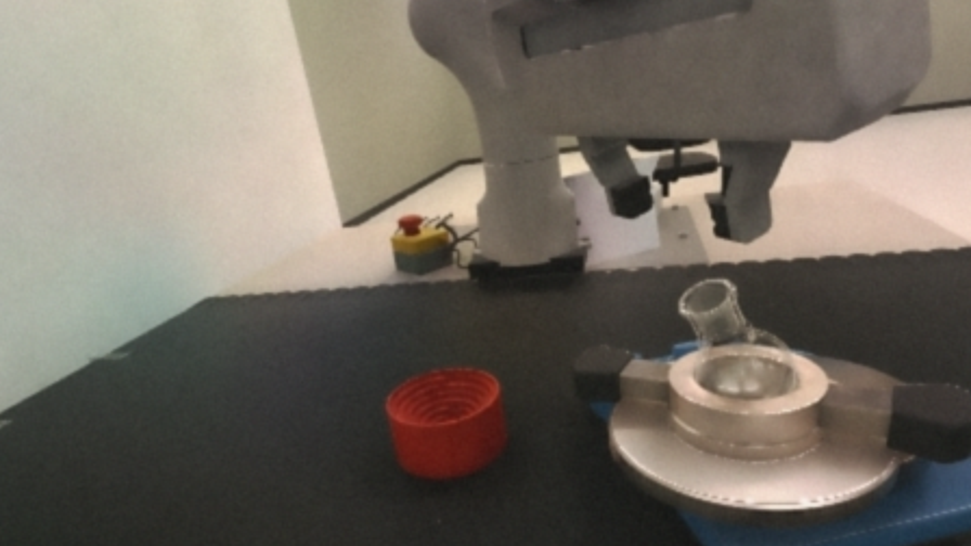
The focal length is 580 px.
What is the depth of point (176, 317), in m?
0.971
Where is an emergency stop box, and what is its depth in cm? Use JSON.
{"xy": [423, 256], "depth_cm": 97.5}
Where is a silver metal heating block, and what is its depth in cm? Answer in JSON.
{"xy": [705, 445], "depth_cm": 29.4}
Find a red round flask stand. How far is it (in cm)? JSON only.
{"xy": [438, 434], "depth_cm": 44.6}
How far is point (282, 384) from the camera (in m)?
0.668
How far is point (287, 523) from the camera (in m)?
0.439
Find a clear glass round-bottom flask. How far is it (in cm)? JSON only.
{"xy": [716, 313], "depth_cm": 26.6}
